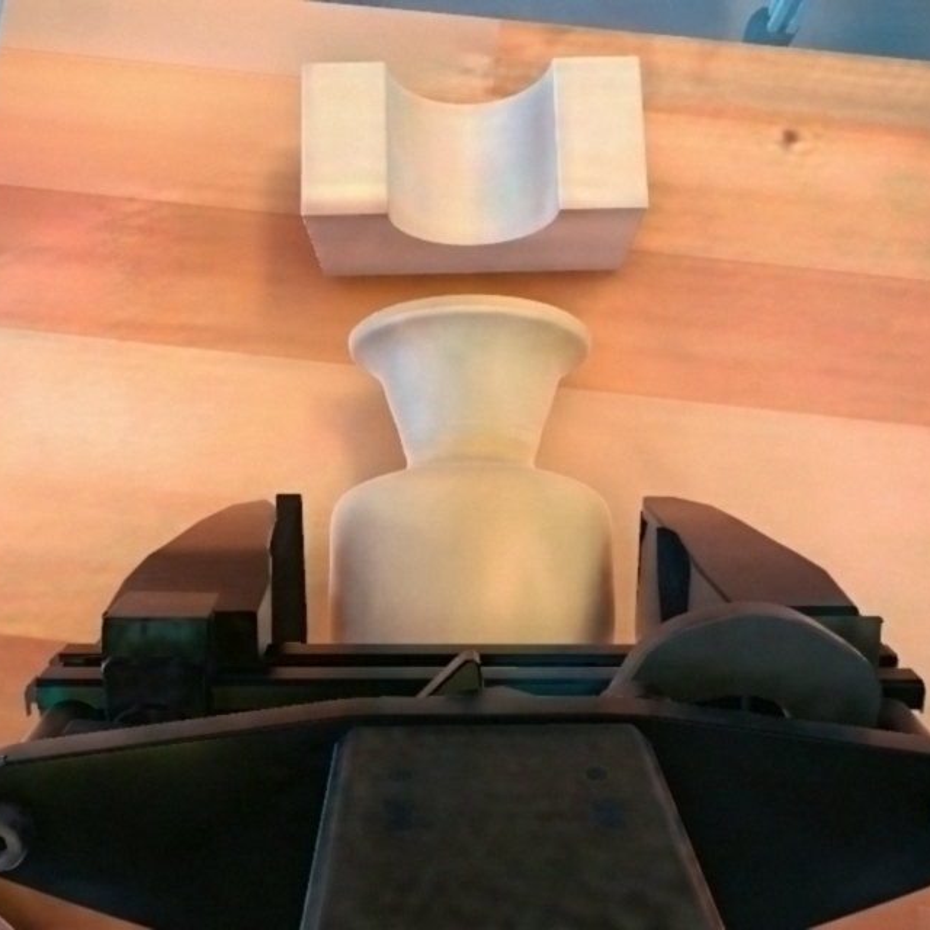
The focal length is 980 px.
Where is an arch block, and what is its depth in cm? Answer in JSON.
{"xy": [454, 172], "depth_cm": 18.6}
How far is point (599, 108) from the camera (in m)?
0.17
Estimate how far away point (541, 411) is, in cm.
16.5
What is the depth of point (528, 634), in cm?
14.0
